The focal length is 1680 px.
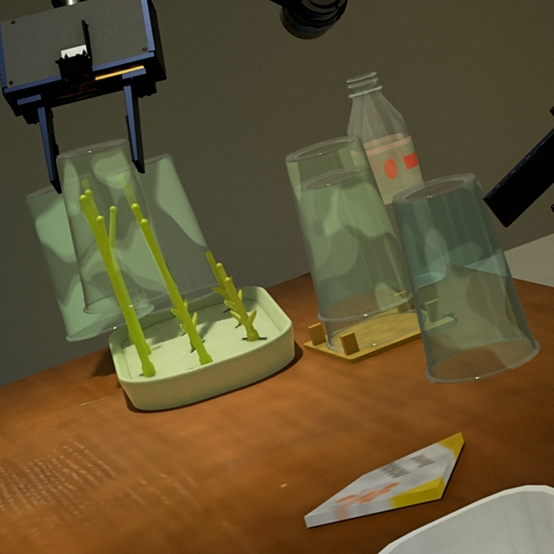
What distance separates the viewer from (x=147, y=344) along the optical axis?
1.63 meters

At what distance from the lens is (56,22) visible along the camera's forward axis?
163.3cm

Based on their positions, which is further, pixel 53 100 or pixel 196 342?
pixel 53 100

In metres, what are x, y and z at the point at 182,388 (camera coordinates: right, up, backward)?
(-0.084, -0.099, -1.492)

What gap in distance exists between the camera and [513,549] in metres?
0.91

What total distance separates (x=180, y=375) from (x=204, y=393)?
0.03 m

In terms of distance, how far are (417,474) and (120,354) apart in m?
0.58

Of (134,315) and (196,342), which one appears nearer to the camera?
(196,342)

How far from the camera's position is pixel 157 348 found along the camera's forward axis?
1.64 m

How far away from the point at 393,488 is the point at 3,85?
27.06 inches

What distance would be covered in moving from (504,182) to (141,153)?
1.690 feet

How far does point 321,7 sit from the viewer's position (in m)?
1.76

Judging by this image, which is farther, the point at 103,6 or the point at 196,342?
the point at 103,6

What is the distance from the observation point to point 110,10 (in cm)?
162.8

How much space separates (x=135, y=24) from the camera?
63.60 inches

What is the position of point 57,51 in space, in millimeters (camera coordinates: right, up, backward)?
(-212, 218, -1619)

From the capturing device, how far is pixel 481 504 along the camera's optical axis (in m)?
0.91
